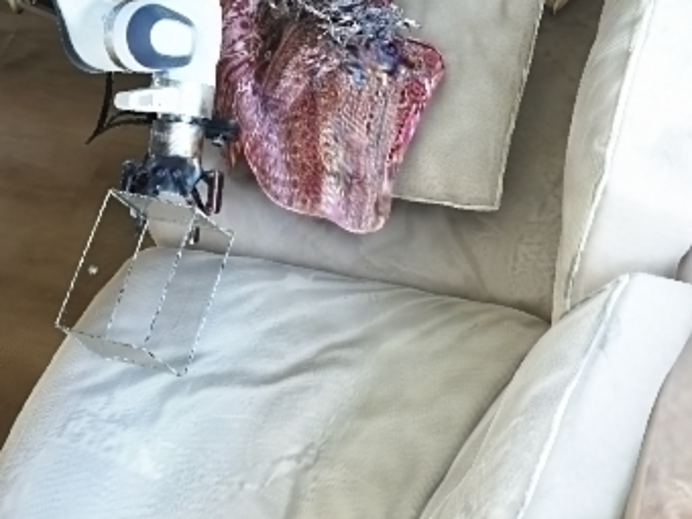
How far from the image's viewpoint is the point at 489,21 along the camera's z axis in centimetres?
181.4

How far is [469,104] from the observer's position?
5.800ft

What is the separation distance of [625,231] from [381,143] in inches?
18.96

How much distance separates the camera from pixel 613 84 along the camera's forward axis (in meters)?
1.410

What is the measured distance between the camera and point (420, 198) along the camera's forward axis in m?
1.769

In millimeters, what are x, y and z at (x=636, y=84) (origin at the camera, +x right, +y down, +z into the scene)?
(316, -191, 1375)

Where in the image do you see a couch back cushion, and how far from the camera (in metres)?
(605, 204), 1.328 metres

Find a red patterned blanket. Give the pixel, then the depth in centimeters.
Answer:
(300, 106), 176.1 centimeters

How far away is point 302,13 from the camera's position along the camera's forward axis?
1772 millimetres

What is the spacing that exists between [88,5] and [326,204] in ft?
1.381

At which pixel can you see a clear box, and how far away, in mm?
(139, 253), 1623 mm

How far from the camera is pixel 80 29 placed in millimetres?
1689

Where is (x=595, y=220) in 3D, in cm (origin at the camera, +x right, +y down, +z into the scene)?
(26.8, -4.2, 136.0)

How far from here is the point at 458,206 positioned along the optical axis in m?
1.744

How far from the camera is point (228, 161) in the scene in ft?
6.140

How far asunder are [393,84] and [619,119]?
18.68 inches

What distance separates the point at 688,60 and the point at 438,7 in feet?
1.736
